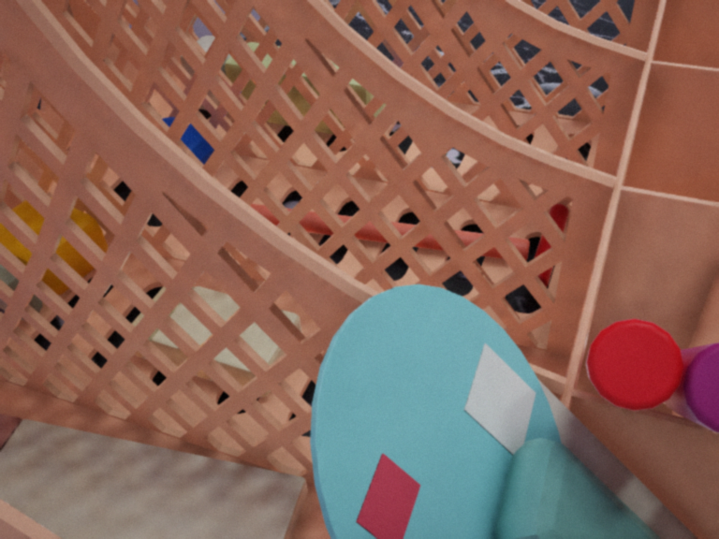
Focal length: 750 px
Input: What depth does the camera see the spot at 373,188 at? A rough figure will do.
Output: 34 centimetres
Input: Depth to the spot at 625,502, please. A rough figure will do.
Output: 16 centimetres
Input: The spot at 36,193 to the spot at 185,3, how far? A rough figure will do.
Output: 8 centimetres
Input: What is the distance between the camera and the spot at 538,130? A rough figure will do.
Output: 36 centimetres
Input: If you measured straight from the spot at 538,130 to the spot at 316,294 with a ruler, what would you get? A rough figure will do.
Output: 23 centimetres
